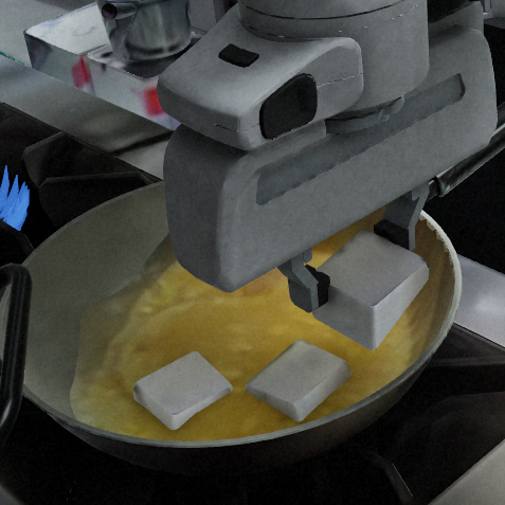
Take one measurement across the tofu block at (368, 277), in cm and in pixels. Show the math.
Actual span: about 5.8 cm
Opposite edges: (332, 328), (394, 244)
Span in the image = sqrt((394 - 332)^2 + (328 - 244)^2) = 104 px
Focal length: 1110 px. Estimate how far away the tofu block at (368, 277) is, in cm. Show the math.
Distance = focal length * actual span / span in the image = 1110 * 5.8 / 104 = 61.9 cm
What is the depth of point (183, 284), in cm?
77.8
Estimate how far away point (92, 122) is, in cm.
110.8
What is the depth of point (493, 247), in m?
1.007
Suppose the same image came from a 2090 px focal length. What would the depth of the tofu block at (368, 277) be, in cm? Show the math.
Distance = focal length * actual span / span in the image = 2090 * 5.8 / 104 = 116.6 cm
